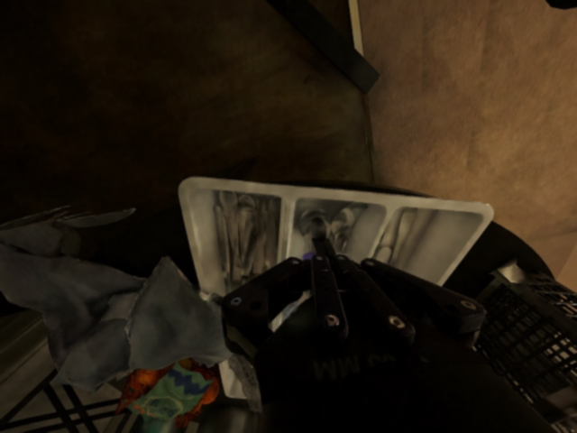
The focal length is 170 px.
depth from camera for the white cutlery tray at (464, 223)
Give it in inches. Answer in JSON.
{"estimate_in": 6.8}

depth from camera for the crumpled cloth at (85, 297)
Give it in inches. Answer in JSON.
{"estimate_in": 8.7}

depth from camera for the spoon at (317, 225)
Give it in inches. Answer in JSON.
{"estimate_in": 6.2}

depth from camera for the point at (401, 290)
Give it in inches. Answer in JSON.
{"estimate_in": 3.9}

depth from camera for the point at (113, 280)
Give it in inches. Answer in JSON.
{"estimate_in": 9.4}

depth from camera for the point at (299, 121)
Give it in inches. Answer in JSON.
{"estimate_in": 31.5}

